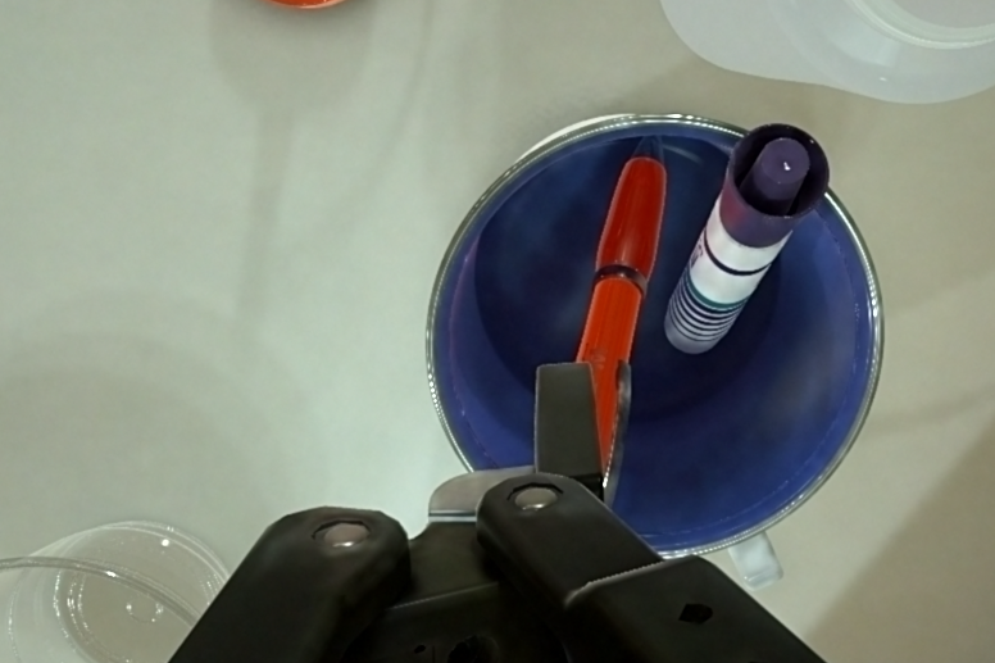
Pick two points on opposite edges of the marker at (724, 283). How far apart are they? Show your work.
True size: about 1.6 cm
Edge pixels: (687, 263), (748, 297)
Apparent size = sqrt((748 - 687)^2 + (297 - 263)^2) = 70 px
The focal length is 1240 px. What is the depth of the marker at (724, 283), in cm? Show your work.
Distance from the camera = focal length * true size / apparent size = 1240 * 1.6 / 70 = 28.3 cm
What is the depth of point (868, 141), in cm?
33.8
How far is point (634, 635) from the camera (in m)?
0.094
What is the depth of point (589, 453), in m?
0.137
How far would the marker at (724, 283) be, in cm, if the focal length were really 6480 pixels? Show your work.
Distance from the camera = focal length * true size / apparent size = 6480 * 1.6 / 70 = 148.1 cm
